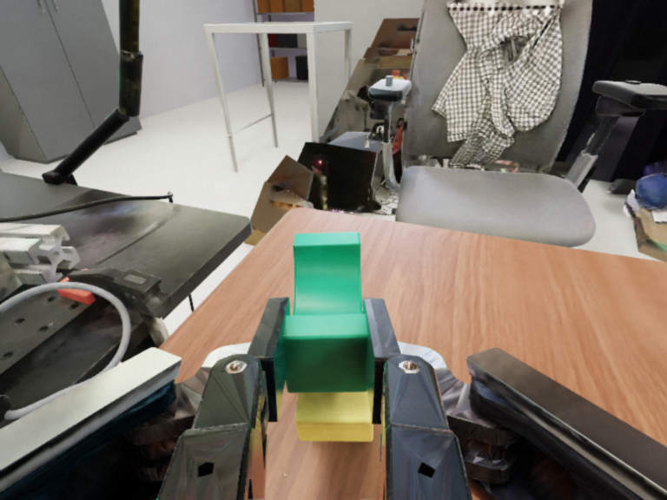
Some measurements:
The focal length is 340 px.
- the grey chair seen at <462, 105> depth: 105.5cm
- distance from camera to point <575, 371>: 19.4cm
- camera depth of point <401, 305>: 23.9cm
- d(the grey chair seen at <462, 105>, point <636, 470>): 116.6cm
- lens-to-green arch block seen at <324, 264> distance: 14.9cm
